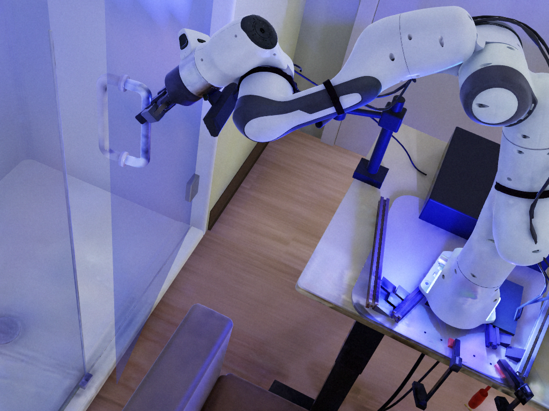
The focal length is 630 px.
the depth at the point at (492, 30) in meters?
1.05

Estimate how far from the lens the point at (520, 188) is. Measure in meters.
1.14

How far away does the point at (82, 245) sit from the point where this was shot in meters?
2.36

Which is further into the scene, the point at (332, 363) or the point at (526, 93)?
point at (332, 363)

From where the camera sits, does the point at (184, 248) lie nearer than the point at (513, 393)?
No

Distance of the point at (332, 363) relative to the point at (184, 248) in meters?
0.70

How much distance lies between the point at (526, 93) and the point at (520, 188), point to point in meters?
0.23

